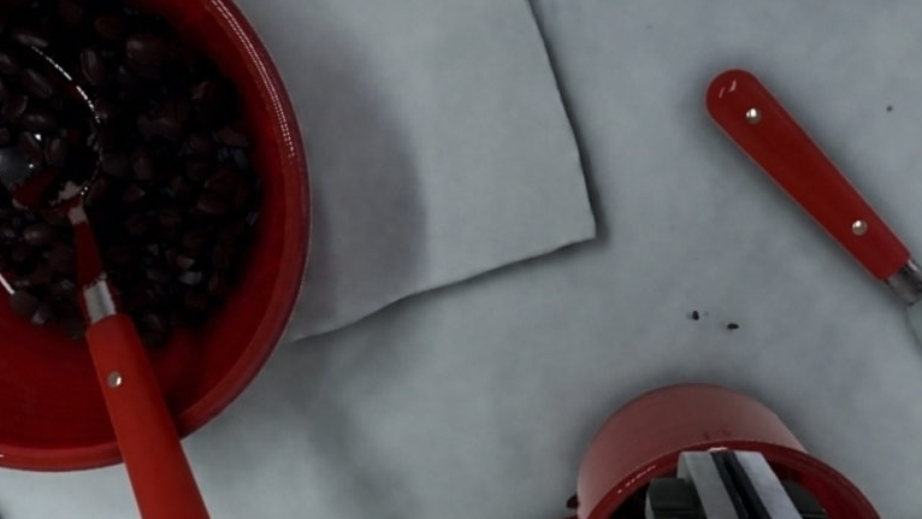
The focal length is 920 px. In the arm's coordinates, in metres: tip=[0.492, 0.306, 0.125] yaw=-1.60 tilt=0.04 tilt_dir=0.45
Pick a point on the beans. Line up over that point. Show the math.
Beans: at (205, 246)
Spot straight below the gripper: (635, 320)
Offset right in the image ≈ -0.144 m
Offset up in the image ≈ 0.024 m
Image right, in the arm's axes = (cos(yaw), sin(yaw)) = (cos(-1.60), sin(-1.60)) = (-0.029, -1.000)
Image up, in the arm's axes = (-sin(yaw), cos(yaw)) = (1.000, -0.029)
Move = offset right × image right + offset up × image up = -0.144 × (-0.029, -1.000) + 0.024 × (1.000, -0.029) = (0.028, 0.143) m
New position = tip + move = (0.492, 0.306) + (0.028, 0.143) = (0.520, 0.449) m
Distance to move = √(0.028² + 0.143²) = 0.146 m
Lined up to begin with (within 0.02 m)? 0.146 ≥ 0.02, so no
